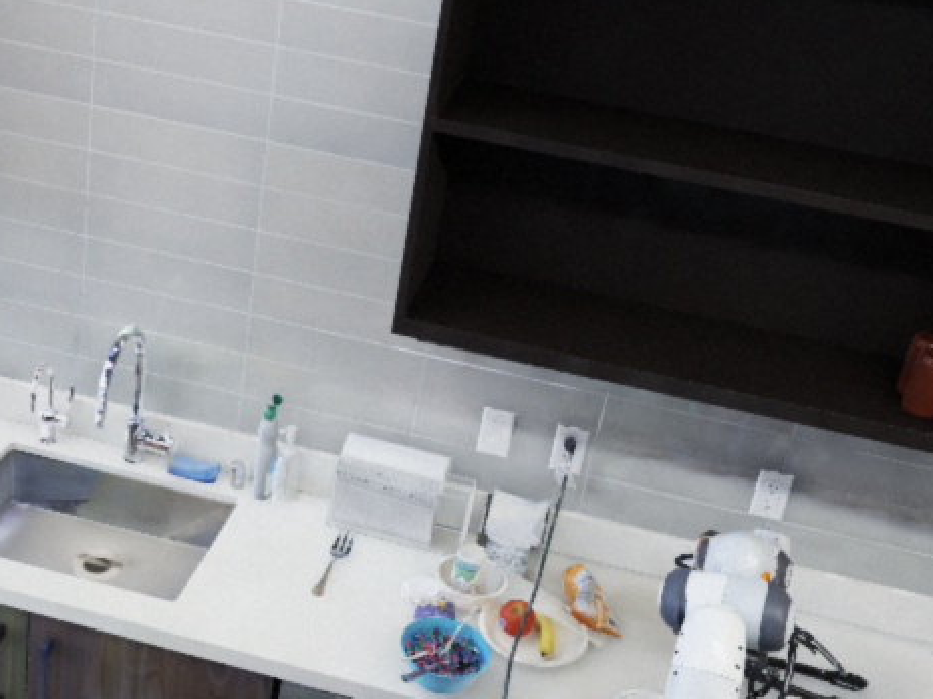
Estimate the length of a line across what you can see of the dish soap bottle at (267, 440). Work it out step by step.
Actual size ≈ 24.1 cm
Edges: (261, 499), (273, 397)
Size in pixels = √((273 - 261)² + (499 - 397)²) = 103 px
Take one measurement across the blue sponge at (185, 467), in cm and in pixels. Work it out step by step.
Actual size ≈ 12.2 cm
Edges: (167, 463), (217, 474)
Size in pixels = √((217 - 167)² + (474 - 463)²) = 51 px
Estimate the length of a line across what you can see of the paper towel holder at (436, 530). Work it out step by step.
Actual size ≈ 31.5 cm
Edges: (330, 491), (469, 519)
Size in pixels = √((469 - 330)² + (519 - 491)²) = 142 px
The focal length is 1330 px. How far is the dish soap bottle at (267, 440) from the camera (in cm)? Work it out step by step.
Distance from the camera = focal length · actual size / size in pixels = 1330 · 24.1 / 103 = 311.2 cm
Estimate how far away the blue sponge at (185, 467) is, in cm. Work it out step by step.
Distance from the camera = focal length · actual size / size in pixels = 1330 · 12.2 / 51 = 318.2 cm
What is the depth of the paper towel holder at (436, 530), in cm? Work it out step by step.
Distance from the camera = focal length · actual size / size in pixels = 1330 · 31.5 / 142 = 295.0 cm
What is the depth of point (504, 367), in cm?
290.9
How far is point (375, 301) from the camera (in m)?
2.91
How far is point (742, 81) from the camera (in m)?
2.56
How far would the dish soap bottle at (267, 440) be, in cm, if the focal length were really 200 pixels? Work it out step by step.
Distance from the camera = focal length · actual size / size in pixels = 200 · 24.1 / 103 = 46.8 cm
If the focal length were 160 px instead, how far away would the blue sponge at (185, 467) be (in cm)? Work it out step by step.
Distance from the camera = focal length · actual size / size in pixels = 160 · 12.2 / 51 = 38.3 cm
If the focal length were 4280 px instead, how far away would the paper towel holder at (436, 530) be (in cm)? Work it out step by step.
Distance from the camera = focal length · actual size / size in pixels = 4280 · 31.5 / 142 = 949.4 cm
